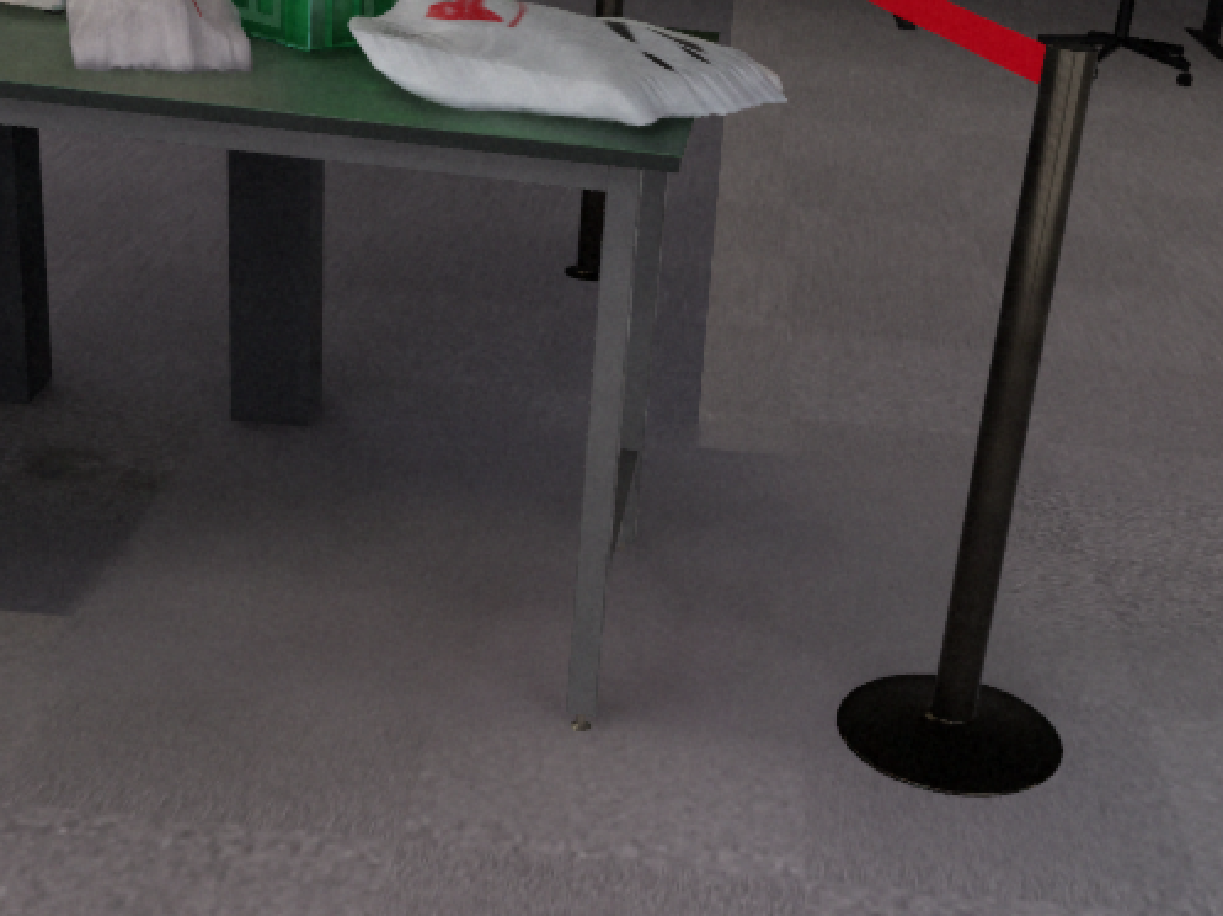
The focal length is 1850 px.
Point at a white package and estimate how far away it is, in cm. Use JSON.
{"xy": [572, 82], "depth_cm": 219.9}
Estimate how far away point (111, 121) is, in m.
2.203
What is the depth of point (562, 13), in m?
2.376
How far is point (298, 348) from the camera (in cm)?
328.1
